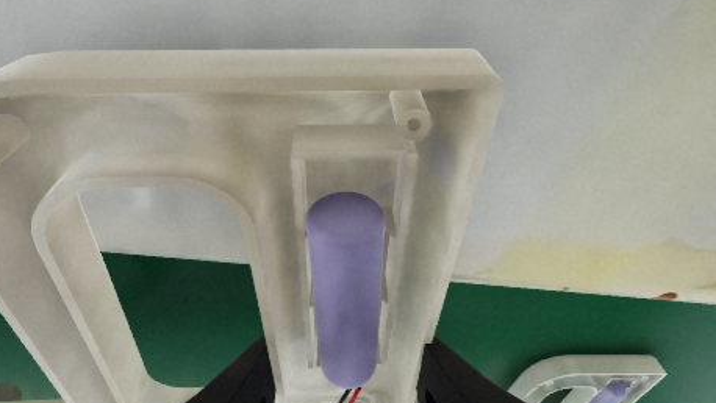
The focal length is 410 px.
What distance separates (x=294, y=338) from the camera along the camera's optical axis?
0.111m

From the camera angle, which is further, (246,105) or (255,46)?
(255,46)

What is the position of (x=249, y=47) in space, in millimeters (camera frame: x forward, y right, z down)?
(90, -24, -34)

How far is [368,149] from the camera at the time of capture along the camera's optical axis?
0.214ft

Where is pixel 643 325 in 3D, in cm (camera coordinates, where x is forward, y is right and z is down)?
(24.3, 17.3, 7.5)

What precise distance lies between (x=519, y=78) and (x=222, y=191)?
0.075 metres

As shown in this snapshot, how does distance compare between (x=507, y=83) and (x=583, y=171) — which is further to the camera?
(x=583, y=171)

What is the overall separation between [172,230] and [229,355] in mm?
140

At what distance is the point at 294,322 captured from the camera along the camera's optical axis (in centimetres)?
10.8

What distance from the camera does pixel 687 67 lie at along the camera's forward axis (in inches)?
3.85

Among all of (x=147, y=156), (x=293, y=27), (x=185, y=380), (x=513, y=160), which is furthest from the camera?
(x=185, y=380)

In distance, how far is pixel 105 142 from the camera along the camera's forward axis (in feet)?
0.229

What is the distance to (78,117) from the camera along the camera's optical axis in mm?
69

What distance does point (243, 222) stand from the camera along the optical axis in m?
0.068

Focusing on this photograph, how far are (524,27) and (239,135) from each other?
66mm

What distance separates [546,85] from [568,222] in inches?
2.16

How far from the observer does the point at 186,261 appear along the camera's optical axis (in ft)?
0.593
